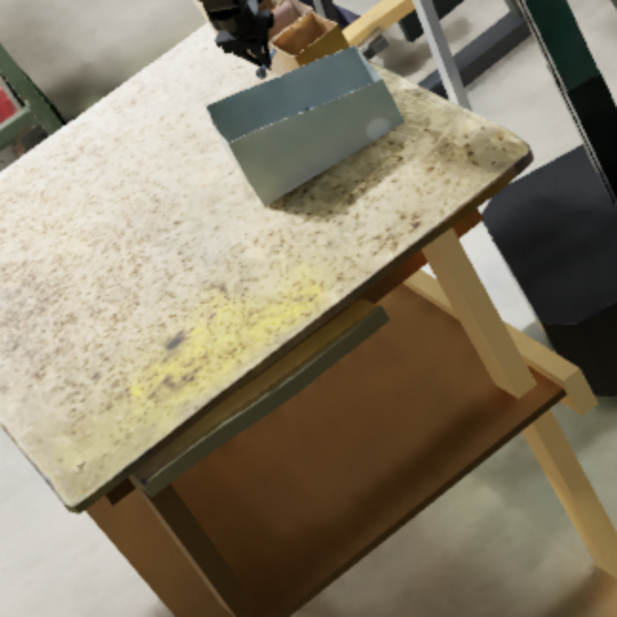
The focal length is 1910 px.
Does the grey bin at 261,114 sit beyond the 1.6 meters mark from the camera? True or false? true
Does the spot at pixel 579,242 sit beyond the 5.1 meters mark from the camera? True or false? false
Does the spot at pixel 458,88 sit beyond the 2 meters mark from the camera? True or false? true
Does the spot at pixel 302,422 sit beyond the 7.2 meters mark from the camera? True or false? false
Does the spot at pixel 578,101 sit beyond the 2.1 meters mark from the camera? True or false? true
Does the spot at pixel 327,118 sit beyond the 1.7 meters mark from the camera? True or false? true
